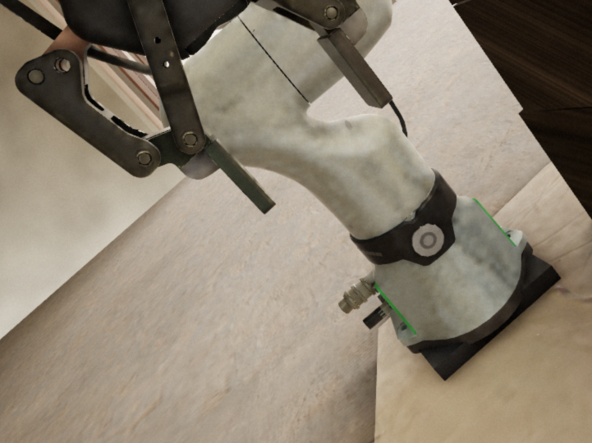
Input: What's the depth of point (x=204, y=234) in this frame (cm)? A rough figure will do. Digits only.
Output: 184
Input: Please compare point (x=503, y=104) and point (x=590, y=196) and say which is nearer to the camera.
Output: point (x=590, y=196)
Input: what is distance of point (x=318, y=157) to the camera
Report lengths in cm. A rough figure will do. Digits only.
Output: 55
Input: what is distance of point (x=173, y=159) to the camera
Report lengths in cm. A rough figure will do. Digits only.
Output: 24
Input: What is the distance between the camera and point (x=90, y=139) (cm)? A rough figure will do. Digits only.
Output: 22
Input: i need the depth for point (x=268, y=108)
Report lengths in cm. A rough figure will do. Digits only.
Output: 53
